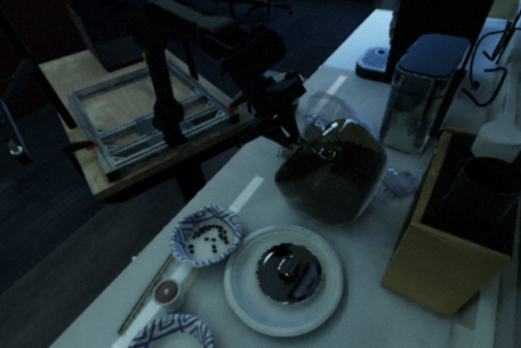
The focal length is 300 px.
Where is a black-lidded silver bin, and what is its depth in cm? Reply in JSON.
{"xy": [436, 89], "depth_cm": 65.2}
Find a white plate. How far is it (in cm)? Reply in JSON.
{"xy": [314, 312], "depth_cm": 52.3}
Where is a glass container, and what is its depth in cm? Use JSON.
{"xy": [323, 162], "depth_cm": 53.2}
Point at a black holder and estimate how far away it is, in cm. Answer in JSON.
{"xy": [501, 185], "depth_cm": 39.0}
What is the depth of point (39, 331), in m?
1.395
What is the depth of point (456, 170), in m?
0.460
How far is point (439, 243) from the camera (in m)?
0.405
